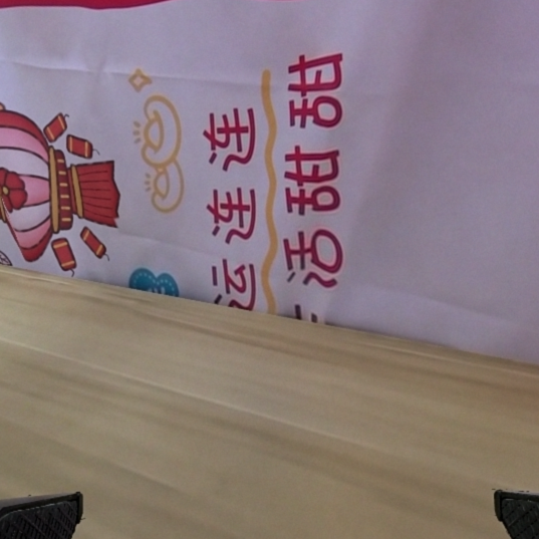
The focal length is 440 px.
How far to go forward till I'm level with the spot at (50, 430)? Give it in inches. Leave out the unit. Answer: 9.4
how do i move the hand so it points straight at the spot at (122, 508), left/right and up/down
Give it in inches. Leave out the unit. Positive means left and down. Answer: [3.3, 3.7]
From the jaws, how far left or right is the spot at (140, 338)? Give it in inches. Leave out the unit. Count left as positive. Answer: 4.8
The spot at (50, 430), left of the hand or right of it? Answer: left
